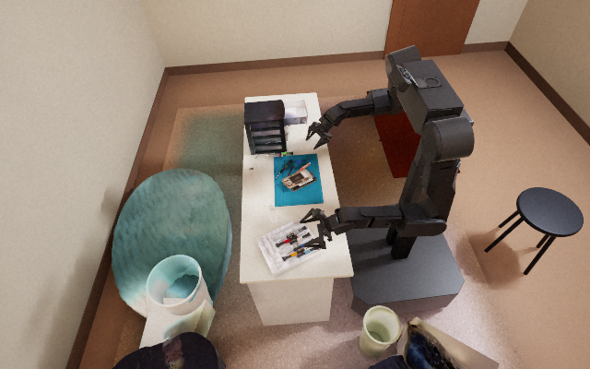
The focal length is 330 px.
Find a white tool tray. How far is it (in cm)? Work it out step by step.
Location: (277, 234)
Endpoints: (263, 258), (312, 233)
Span in pixels = √((312 − 263)² + (258 − 233)²) = 55 px
True span ≈ 23.5 cm
Distance = focal length × true span / span in pixels = 330 × 23.5 / 55 = 141.0 cm
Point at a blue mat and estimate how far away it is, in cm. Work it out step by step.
Location: (304, 195)
Endpoints: (273, 181), (320, 178)
Span in pixels = √((320 − 273)² + (181 − 178)²) = 47 px
True span ≈ 23.4 cm
Distance = focal length × true span / span in pixels = 330 × 23.4 / 47 = 164.3 cm
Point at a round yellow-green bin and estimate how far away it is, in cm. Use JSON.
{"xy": [374, 330], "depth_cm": 185.2}
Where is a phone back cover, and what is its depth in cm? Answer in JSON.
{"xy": [302, 177], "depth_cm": 164.3}
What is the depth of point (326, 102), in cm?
319.4
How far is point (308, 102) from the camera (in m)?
2.04
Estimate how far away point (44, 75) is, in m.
1.75
